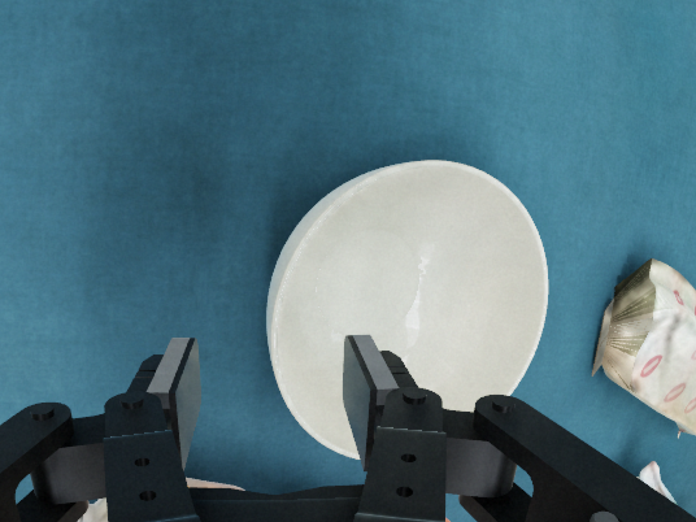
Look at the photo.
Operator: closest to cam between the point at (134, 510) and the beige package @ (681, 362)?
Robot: The point at (134, 510)
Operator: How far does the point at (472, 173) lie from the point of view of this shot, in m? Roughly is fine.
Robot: About 0.19 m
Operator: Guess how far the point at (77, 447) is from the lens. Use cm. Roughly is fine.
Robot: About 10 cm
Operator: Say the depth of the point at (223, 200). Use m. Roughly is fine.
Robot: About 0.22 m
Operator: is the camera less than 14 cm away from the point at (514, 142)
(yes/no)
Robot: No
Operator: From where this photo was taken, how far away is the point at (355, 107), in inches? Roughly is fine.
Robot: About 9 in
